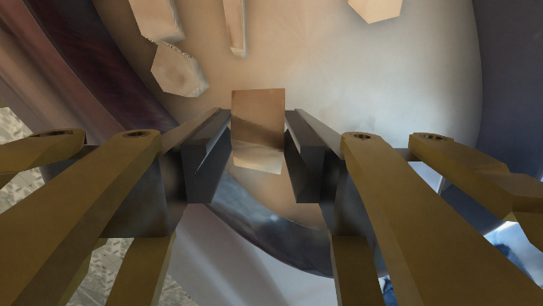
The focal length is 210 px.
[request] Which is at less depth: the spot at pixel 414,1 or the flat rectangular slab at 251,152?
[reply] flat rectangular slab at 251,152
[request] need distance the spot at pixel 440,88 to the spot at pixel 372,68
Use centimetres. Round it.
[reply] 6
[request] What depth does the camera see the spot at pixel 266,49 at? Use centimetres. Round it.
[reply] 16
